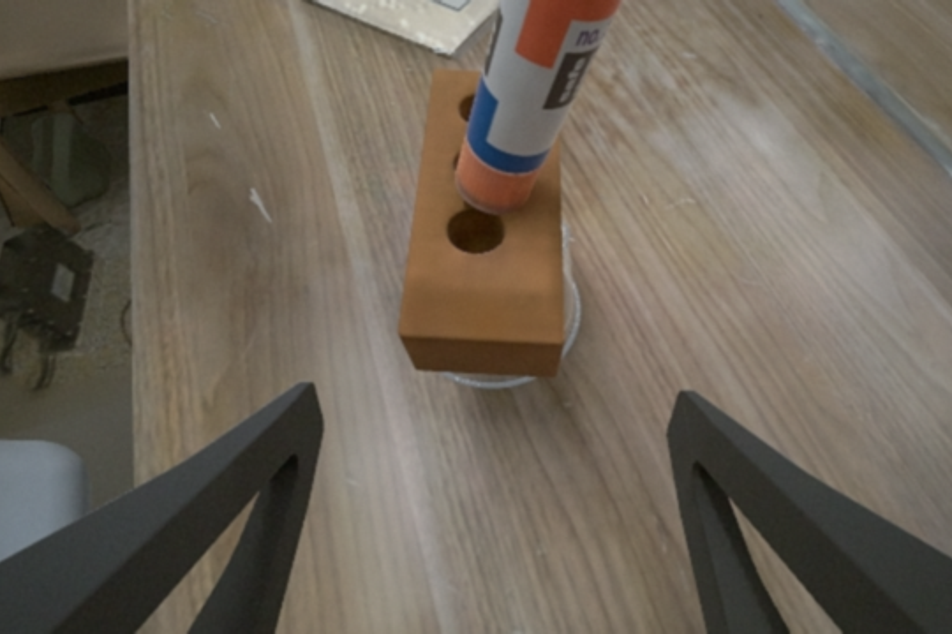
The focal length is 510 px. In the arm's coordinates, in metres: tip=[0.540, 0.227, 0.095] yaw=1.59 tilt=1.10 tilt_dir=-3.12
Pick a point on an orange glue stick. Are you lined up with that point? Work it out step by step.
Orange glue stick: pixel (542, 97)
Going straight down, the gripper lands at: (489, 491)
Offset right in the picture ≈ 0.010 m
Offset up in the picture ≈ 0.074 m
Picture right, in the arm's axes = (cos(yaw), sin(yaw)) = (cos(1.59), sin(1.59)) = (-0.019, 1.000)
Picture up, in the arm's axes = (-sin(yaw), cos(yaw)) = (-1.000, -0.019)
Move = offset right × picture right + offset up × picture up = 0.010 × (-0.019, 1.000) + 0.074 × (-1.000, -0.019) = (-0.074, 0.009) m
Goal = tip + move = (0.540, 0.227) + (-0.074, 0.009) = (0.466, 0.236) m
Length of the move = √((-0.074)² + 0.009²) = 0.075 m
Lined up (within 0.02 m)? 0.075 ≥ 0.02, so no
